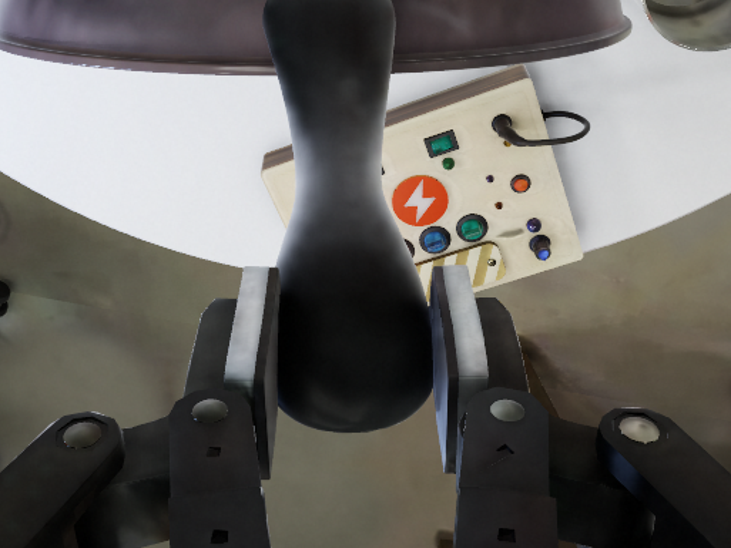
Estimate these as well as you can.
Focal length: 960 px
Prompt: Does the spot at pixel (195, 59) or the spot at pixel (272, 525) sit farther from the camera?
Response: The spot at pixel (272, 525)

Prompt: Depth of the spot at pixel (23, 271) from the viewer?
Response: About 1.60 meters

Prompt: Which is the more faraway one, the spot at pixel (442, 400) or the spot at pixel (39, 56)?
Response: The spot at pixel (39, 56)

